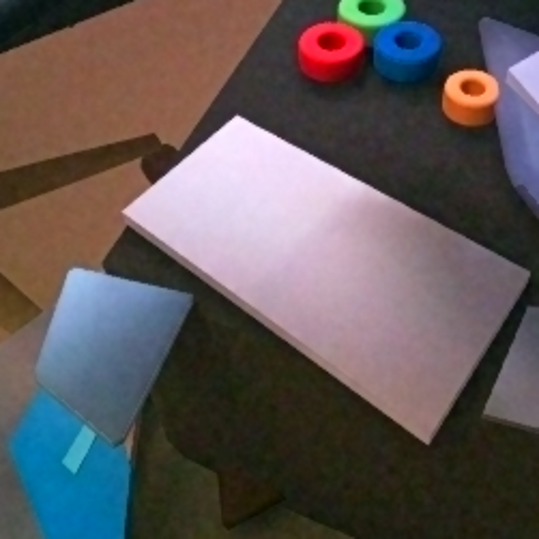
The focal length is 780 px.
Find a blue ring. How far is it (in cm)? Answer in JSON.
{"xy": [419, 46], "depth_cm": 41.6}
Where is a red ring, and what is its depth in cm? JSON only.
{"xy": [323, 61], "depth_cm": 40.0}
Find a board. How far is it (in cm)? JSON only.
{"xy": [404, 353], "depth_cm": 29.2}
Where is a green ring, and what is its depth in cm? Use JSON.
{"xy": [355, 5], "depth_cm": 43.3}
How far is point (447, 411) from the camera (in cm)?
28.1
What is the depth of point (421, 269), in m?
0.319
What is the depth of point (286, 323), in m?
0.301
